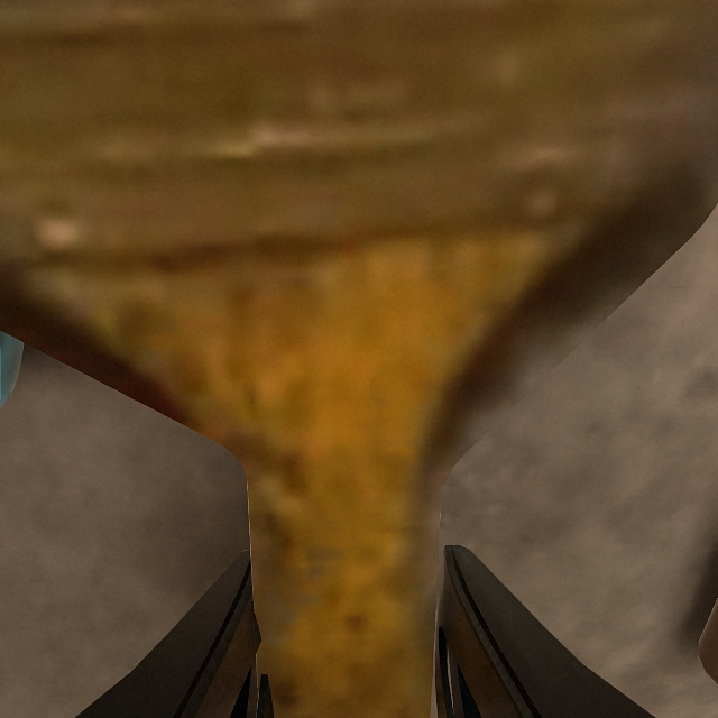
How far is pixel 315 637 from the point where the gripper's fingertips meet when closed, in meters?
0.013

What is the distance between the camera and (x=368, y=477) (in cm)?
7.2

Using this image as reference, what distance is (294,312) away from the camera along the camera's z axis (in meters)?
0.063

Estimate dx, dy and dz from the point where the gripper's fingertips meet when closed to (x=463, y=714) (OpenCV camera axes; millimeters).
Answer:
(16, 13, -14)

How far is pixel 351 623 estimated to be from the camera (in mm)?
82

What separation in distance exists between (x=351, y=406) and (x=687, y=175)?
0.144ft

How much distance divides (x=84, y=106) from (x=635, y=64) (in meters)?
0.052

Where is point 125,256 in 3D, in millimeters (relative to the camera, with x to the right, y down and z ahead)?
(-24, -10, 59)

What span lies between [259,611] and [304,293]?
0.152 ft

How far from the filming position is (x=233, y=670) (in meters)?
0.067

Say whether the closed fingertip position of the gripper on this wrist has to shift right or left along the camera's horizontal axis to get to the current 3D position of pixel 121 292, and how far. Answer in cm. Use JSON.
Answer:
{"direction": "left", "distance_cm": 2.3}

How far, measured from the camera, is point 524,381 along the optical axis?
6.8 cm

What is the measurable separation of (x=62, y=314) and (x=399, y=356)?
3.7 centimetres

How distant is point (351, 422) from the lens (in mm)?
69

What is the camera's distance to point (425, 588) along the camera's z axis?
80 mm

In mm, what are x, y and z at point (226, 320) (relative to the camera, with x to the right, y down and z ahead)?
(-14, -4, 62)

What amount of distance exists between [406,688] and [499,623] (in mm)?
28

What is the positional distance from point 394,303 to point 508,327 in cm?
1.4

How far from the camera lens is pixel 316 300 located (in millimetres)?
62

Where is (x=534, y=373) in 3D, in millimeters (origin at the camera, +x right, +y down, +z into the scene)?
(21, 2, 68)

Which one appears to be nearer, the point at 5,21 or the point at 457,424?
the point at 5,21

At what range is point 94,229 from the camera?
5.7 centimetres
